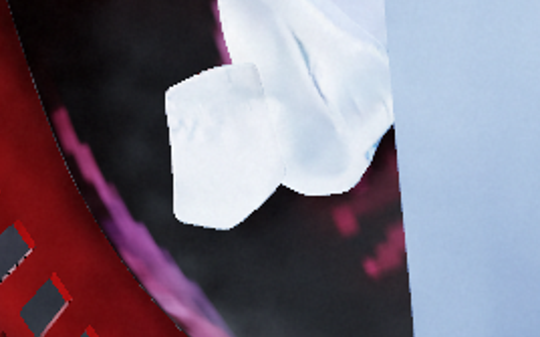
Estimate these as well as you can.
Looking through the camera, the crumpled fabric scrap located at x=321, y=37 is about 386 mm away.
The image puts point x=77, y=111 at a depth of 511 mm.
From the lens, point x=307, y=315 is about 439 mm away.
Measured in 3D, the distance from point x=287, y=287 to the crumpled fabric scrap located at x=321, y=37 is 93 mm.
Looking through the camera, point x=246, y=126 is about 410 mm away.
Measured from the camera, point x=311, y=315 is 437 mm away.
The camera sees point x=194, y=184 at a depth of 416 mm.
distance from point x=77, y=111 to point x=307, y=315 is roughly 126 mm
